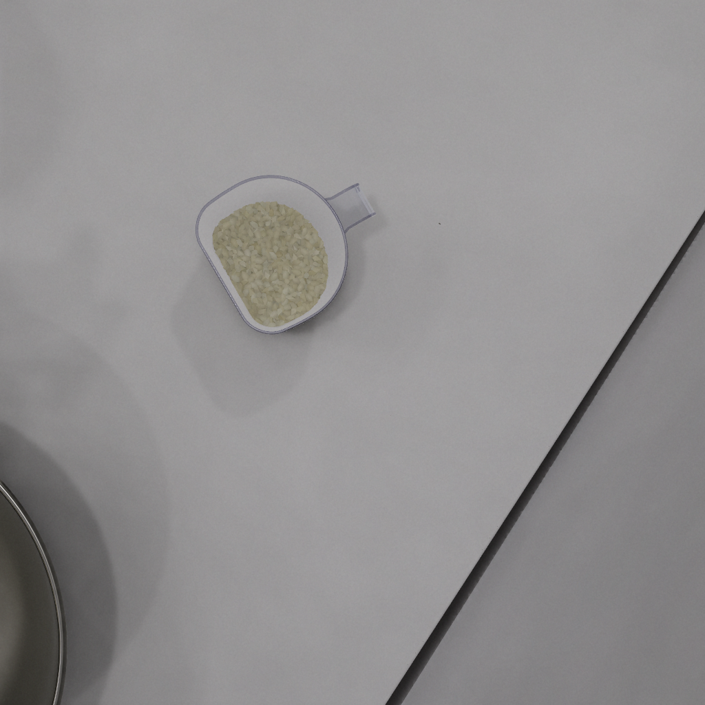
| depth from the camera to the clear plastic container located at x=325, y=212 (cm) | 63.4 |
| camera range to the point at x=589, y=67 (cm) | 71.2 |
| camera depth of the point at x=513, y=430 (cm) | 70.7 |
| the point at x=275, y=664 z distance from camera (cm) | 69.5 |
